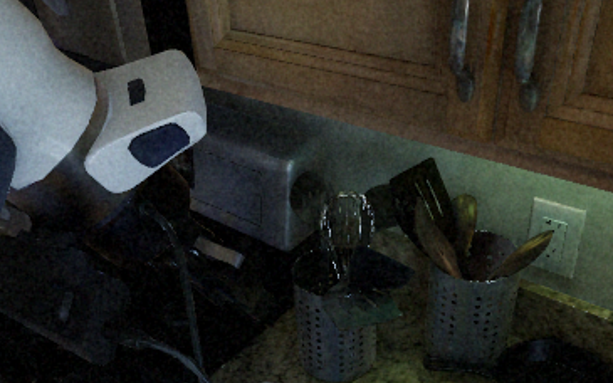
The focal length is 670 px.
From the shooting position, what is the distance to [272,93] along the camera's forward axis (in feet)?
2.509

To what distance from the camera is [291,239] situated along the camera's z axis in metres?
1.114

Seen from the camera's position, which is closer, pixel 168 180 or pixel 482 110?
pixel 168 180

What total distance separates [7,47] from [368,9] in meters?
0.384

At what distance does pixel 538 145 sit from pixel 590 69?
66mm

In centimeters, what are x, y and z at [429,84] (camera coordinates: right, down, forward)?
(10.1, -8.9, 61.3)

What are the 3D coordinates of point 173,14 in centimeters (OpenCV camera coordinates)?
(-15.6, -20.4, 78.6)

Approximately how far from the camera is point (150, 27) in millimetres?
764

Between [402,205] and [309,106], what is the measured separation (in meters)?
0.284

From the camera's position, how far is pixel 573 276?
3.337 feet

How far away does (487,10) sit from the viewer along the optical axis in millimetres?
550

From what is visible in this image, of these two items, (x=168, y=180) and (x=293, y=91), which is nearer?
(x=168, y=180)

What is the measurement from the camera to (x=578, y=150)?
0.559 meters

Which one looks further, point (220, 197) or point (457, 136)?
point (220, 197)

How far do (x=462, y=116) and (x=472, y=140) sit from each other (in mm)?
25

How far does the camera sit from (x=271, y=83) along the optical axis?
2.377 ft

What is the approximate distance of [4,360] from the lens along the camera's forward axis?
1.067 metres
